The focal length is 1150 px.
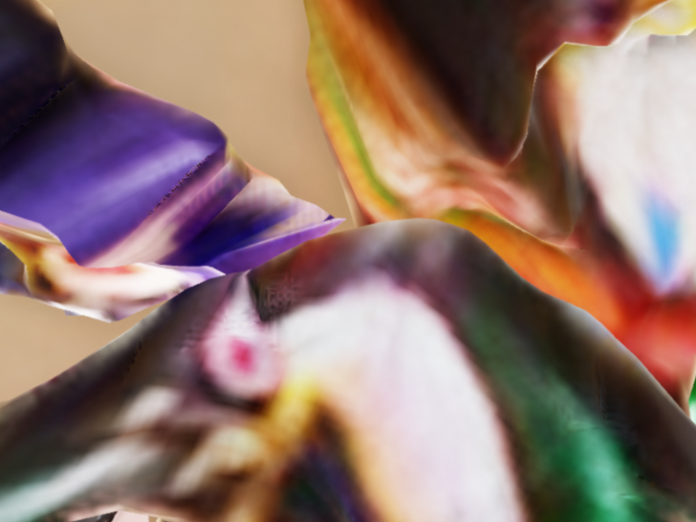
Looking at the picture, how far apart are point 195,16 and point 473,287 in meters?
0.065

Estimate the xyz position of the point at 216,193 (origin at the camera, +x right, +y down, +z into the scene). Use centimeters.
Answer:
(-1.7, -0.9, 14.9)

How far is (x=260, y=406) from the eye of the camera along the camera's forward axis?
0.405 ft

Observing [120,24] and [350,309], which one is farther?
[120,24]

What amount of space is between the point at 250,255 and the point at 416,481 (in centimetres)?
4.3

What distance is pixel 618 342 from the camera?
0.410ft

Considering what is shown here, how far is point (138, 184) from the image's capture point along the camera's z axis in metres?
0.129

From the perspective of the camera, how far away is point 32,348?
0.592 feet

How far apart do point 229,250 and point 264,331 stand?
3.7 cm

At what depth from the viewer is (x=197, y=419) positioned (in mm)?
123

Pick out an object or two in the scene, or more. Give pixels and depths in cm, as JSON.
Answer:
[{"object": "crumpled multicolored scrap", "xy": [565, 497], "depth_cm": 11.3}]

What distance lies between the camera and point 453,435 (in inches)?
4.75

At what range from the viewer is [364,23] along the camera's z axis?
0.527 ft

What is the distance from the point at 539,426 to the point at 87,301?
0.256 feet

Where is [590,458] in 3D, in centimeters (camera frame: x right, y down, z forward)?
(2.3, 1.9, 11.0)

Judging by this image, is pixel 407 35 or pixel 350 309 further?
pixel 407 35

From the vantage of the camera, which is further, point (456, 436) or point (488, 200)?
point (488, 200)

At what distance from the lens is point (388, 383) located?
0.125m
